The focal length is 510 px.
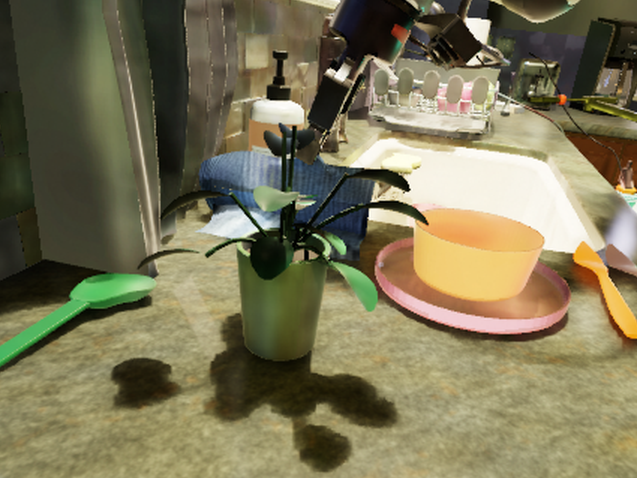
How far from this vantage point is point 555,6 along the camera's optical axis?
0.494m

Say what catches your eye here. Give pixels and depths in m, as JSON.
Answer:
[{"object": "green leafy plant", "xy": [266, 279], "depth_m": 0.311}, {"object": "orange bowl", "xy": [496, 261], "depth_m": 0.422}, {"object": "grey dish rack", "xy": [426, 119], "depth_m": 1.398}, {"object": "green utensil", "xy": [86, 294], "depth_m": 0.404}, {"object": "orange utensil", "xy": [588, 258], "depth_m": 0.564}]

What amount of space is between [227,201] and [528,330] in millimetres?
362

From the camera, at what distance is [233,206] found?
1.980 ft

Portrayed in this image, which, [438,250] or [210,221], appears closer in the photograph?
[438,250]

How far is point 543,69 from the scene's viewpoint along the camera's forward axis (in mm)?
2038

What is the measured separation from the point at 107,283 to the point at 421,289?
0.272 metres

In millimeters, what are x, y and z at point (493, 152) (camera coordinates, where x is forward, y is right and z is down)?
(1272, 437, -215)

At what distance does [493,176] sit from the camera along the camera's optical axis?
49.88 inches

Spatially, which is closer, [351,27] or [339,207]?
[351,27]

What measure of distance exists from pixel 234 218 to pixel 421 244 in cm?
22.1

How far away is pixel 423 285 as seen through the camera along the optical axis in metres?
0.479

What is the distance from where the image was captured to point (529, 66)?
204.8 centimetres

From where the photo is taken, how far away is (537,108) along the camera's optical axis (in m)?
2.090

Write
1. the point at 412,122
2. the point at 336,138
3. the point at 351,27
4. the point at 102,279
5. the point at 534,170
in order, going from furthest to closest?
the point at 412,122, the point at 534,170, the point at 336,138, the point at 351,27, the point at 102,279

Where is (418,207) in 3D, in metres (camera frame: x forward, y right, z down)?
(1.306, 0.258, -0.079)

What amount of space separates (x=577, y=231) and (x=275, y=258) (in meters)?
0.619

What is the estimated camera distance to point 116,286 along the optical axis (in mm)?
418
